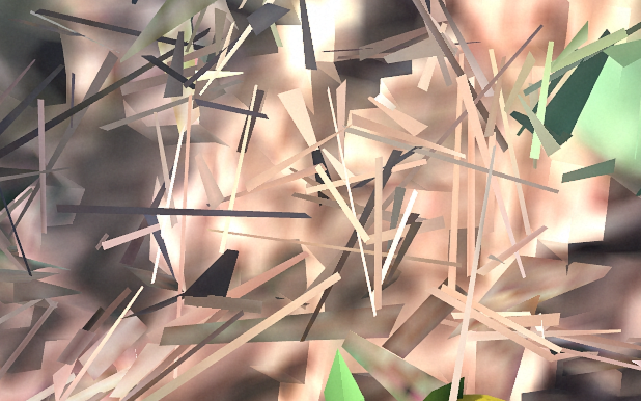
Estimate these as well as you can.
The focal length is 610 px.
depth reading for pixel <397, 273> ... 11.0 cm
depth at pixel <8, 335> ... 11.3 cm
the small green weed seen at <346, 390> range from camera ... 7.6 cm
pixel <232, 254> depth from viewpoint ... 10.6 cm
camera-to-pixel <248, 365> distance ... 11.2 cm
